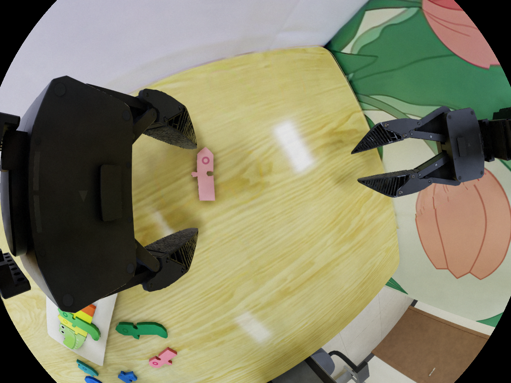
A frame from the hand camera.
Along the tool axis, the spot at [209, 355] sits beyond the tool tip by 2.6 centimetres.
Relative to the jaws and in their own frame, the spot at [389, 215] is 35.3 centimetres right, 6.6 centimetres down and 23.0 centimetres forward.
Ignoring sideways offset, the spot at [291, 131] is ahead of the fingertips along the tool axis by 9.9 centimetres.
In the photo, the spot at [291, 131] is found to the right of the gripper.
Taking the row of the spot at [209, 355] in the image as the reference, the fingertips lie above it.
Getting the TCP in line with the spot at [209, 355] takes 2.1 centimetres left and 29.2 centimetres down.
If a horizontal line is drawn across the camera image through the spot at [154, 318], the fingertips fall above it.
